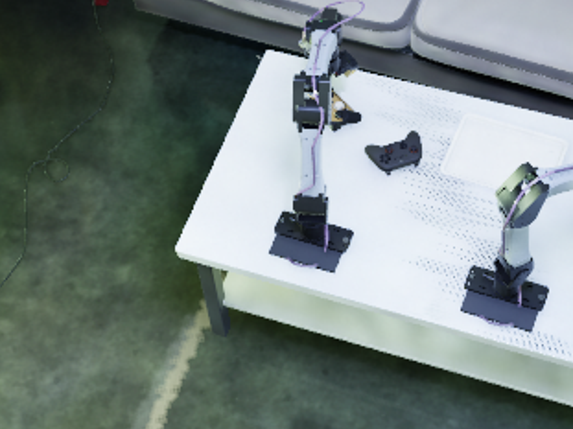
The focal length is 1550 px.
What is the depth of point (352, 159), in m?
4.148
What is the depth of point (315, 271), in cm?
395.0
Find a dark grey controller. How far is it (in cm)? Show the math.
Pixel: (395, 155)
Endpoints: (373, 161), (421, 146)
Size in pixels = sqrt((421 - 373)**2 + (161 - 146)**2) = 50 px
Actual size ~ 13.6 cm
Depth = focal length * actual size / size in pixels = 1550 * 13.6 / 50 = 421.6 cm
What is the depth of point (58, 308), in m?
4.527
